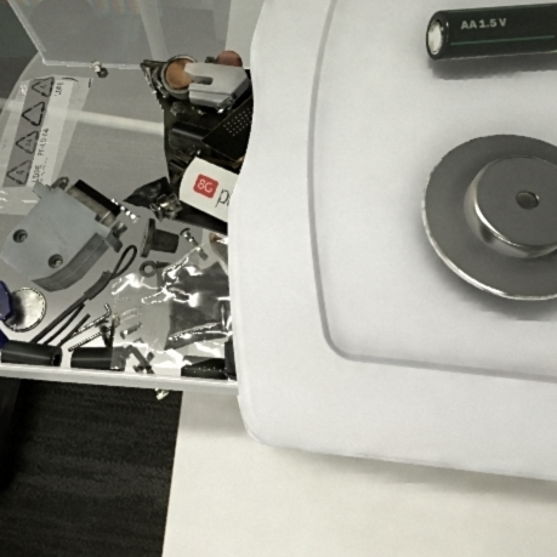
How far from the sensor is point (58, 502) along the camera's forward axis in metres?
0.972

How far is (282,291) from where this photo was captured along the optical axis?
0.409ft

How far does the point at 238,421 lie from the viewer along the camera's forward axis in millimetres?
282

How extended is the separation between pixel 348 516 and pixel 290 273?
19.5 cm

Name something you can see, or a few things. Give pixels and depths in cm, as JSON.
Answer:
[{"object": "metal pulley", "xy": [501, 227], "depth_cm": 11.4}, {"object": "battery", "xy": [484, 38], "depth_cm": 13.9}]

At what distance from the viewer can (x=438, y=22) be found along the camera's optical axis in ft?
0.456

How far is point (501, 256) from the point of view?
0.387 feet

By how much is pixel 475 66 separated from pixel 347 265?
0.269ft

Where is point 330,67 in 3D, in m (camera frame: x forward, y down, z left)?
(0.150, -0.069, -0.017)

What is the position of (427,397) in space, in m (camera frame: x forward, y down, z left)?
(0.119, 0.027, -0.034)

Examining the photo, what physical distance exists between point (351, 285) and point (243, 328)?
0.031 meters

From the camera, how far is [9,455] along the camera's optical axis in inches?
38.93

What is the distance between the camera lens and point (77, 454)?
999 millimetres

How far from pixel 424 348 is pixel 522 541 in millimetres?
208

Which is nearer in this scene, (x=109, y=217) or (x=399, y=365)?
(x=399, y=365)

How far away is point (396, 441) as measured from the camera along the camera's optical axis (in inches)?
4.57

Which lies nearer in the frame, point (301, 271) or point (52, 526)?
point (301, 271)

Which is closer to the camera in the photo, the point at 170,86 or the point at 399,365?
the point at 399,365
